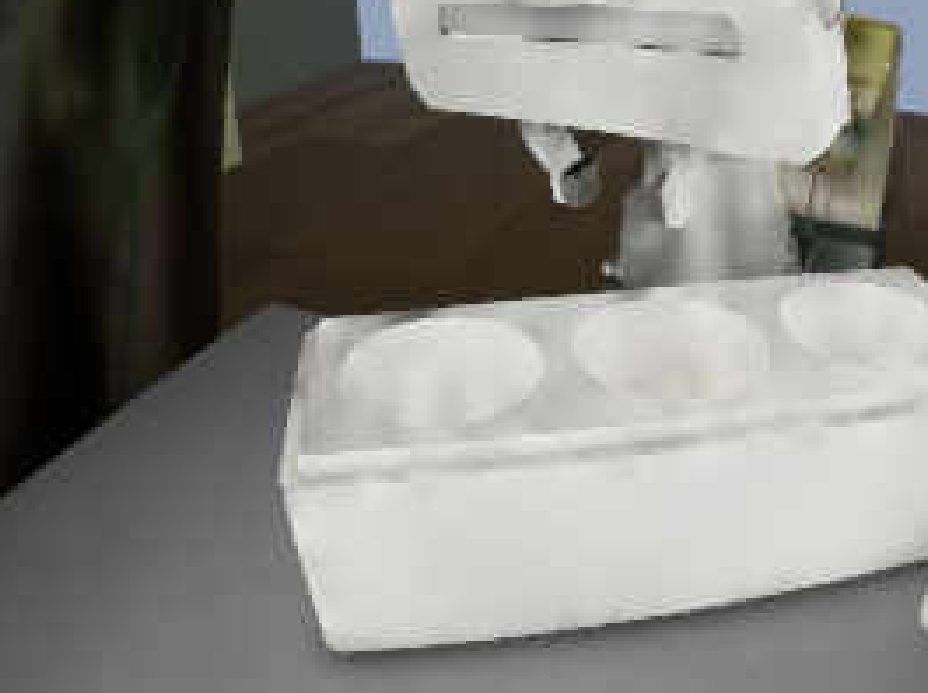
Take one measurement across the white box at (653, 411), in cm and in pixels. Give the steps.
True size ≈ 18.2 cm
Edges: (642, 291), (673, 611)
Size in the image = √((673 − 642)² + (611 − 291)²) = 321 px
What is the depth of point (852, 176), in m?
0.914
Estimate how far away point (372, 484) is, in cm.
34.5
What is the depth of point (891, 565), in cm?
42.8
